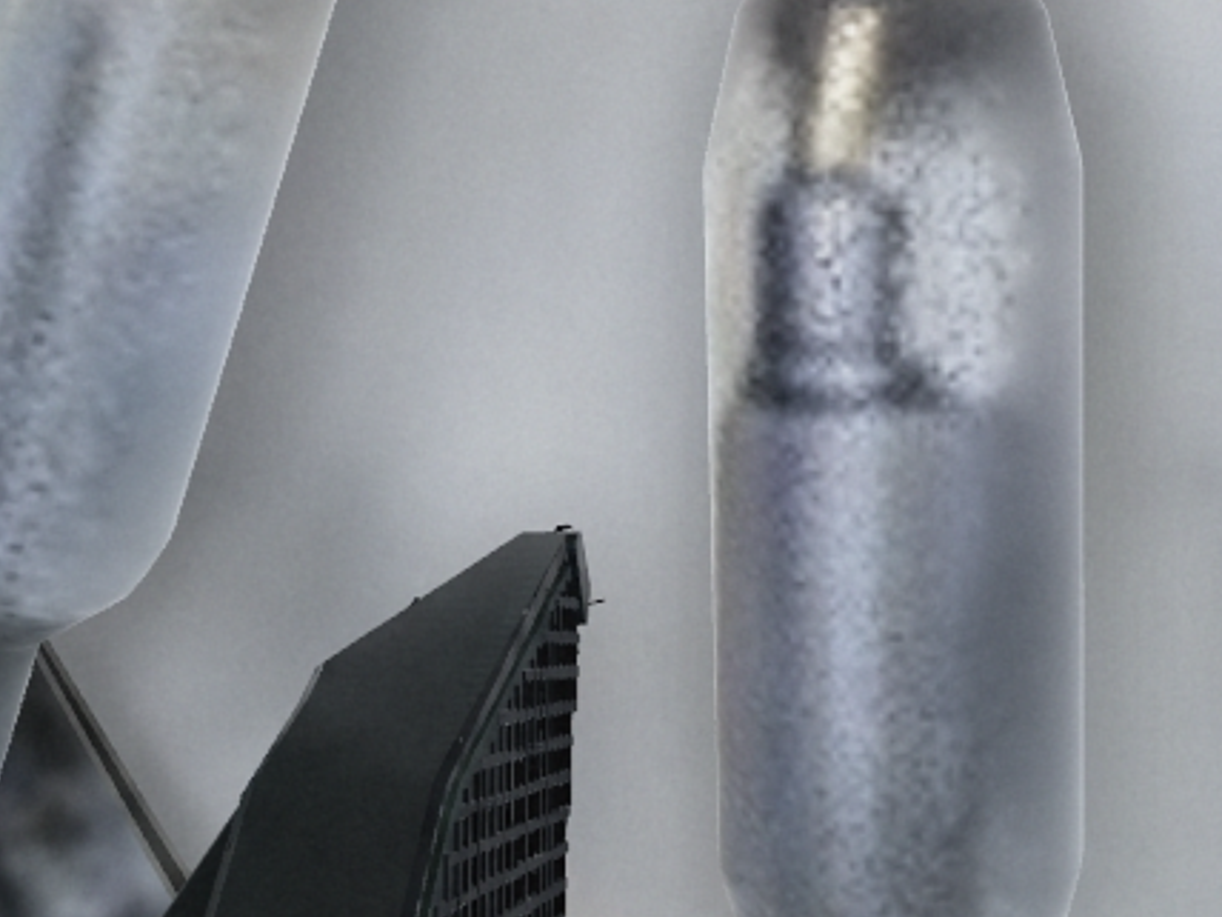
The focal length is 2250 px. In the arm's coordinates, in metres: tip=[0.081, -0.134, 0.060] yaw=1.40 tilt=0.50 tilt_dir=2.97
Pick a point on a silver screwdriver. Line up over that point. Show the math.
Silver screwdriver: at (926, 184)
Going straight down, the gripper lands at: (893, 493)
Offset right in the image ≈ 0.002 m
Offset up in the image ≈ 0.019 m
Image right, in the arm's axes = (cos(yaw), sin(yaw)) = (cos(1.40), sin(1.40)) = (0.170, 0.985)
Image up, in the arm's axes = (-sin(yaw), cos(yaw)) = (-0.985, 0.170)
Move = offset right * image right + offset up * image up = 0.002 * (0.170, 0.985) + 0.019 * (-0.985, 0.170) = (-0.018, 0.005) m
New position = tip + move = (0.081, -0.134) + (-0.018, 0.005) = (0.063, -0.129) m
Distance to move = sqrt((-0.018)^2 + 0.005^2) = 0.019 m
Lined up to begin with (within 0.02 m)? 0.019 < 0.02, so yes
